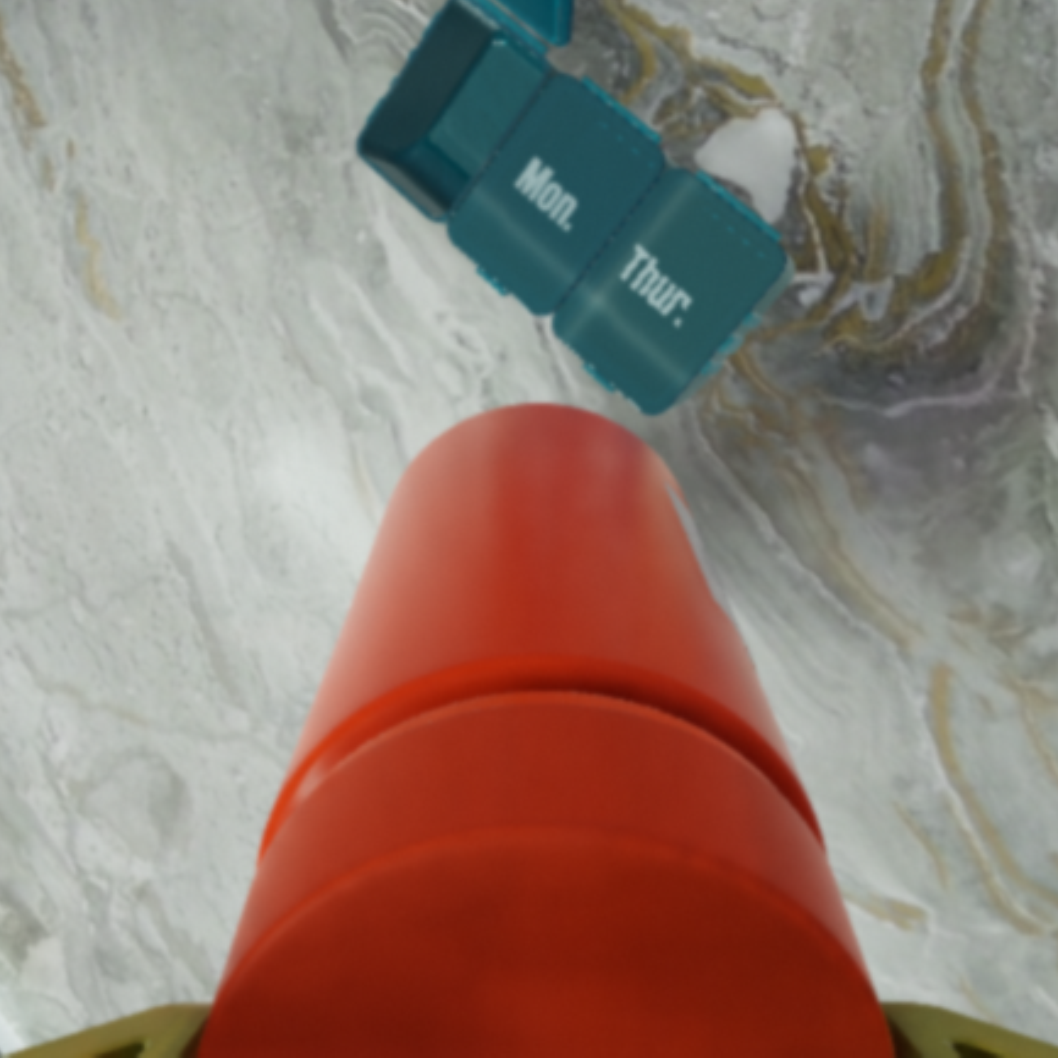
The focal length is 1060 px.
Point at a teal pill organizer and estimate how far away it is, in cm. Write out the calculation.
Pixel: (533, 213)
Edges: (498, 290), (637, 119)
Span in pixels = √((637 - 498)² + (290 - 119)²) = 220 px
True span ≈ 4.1 cm
Distance from the camera = focal length × true span / span in pixels = 1060 × 4.1 / 220 = 19.8 cm
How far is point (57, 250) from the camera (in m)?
0.273
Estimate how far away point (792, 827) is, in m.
0.080
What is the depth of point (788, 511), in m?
0.211
